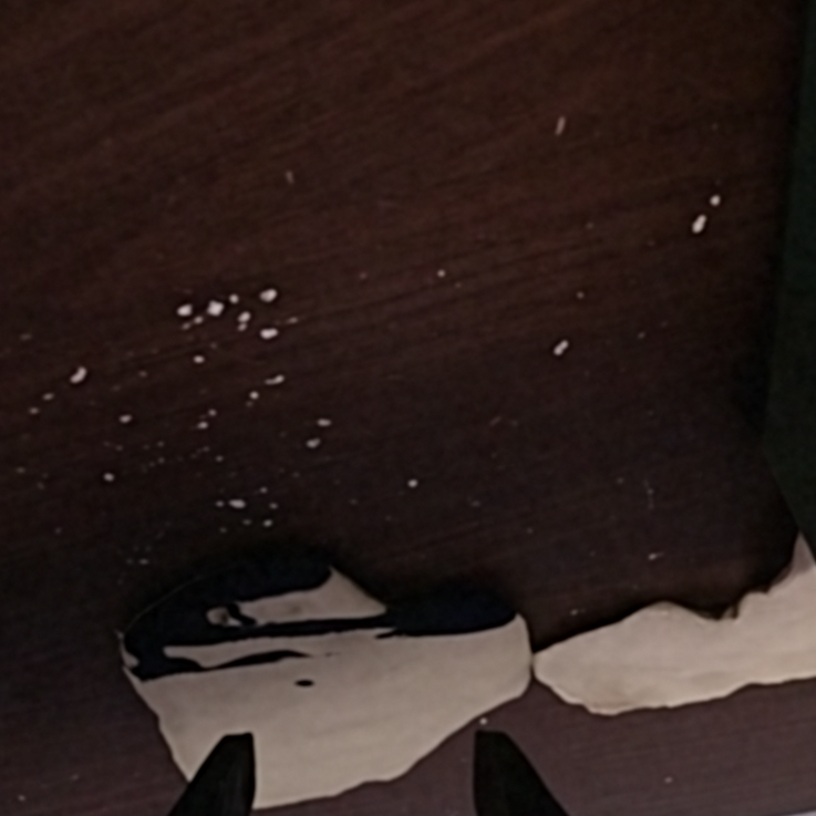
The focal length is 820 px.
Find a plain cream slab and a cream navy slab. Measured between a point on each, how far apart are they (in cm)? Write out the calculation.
Plain cream slab: at (710, 661), depth ~ 39.6 cm
Cream navy slab: at (285, 681), depth ~ 35.6 cm
Difference in the image plane ~ 20.3 cm
Depth difference = 39.6 - 35.6 = 4.0 cm
Total distance = sqrt(difference in the image plane**2 + depth difference**2) = sqrt(20.3**2 + 4.0**2) = 20.7 cm
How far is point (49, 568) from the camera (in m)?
0.30
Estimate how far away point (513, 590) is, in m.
0.34
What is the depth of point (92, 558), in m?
0.30
